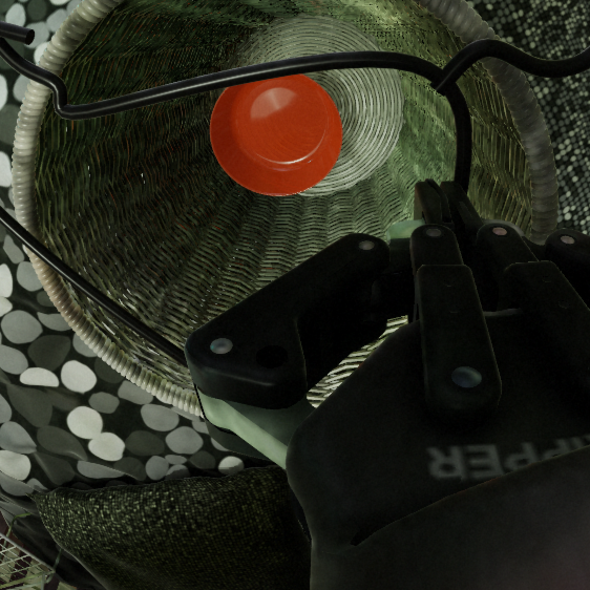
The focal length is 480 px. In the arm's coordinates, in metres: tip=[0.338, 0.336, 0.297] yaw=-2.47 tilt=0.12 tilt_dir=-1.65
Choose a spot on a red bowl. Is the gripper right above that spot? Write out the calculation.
Red bowl: at (248, 123)
Where the gripper would land: (353, 98)
Offset right in the image ≈ -0.101 m
Offset up in the image ≈ -0.022 m
Image right, in the arm's axes = (cos(yaw), sin(yaw)) = (cos(-2.47), sin(-2.47)) = (-0.783, -0.622)
Image up, in the arm's axes = (-sin(yaw), cos(yaw)) = (0.622, -0.783)
Move = offset right × image right + offset up × image up = -0.101 × (-0.783, -0.622) + (-0.022) × (0.622, -0.783) = (0.065, 0.080) m
New position = tip + move = (0.338, 0.336) + (0.065, 0.080) = (0.403, 0.416) m
Length of the move = √(0.065² + 0.080²) = 0.103 m
Lined up (within 0.02 m)? 0.103 ≥ 0.02, so no
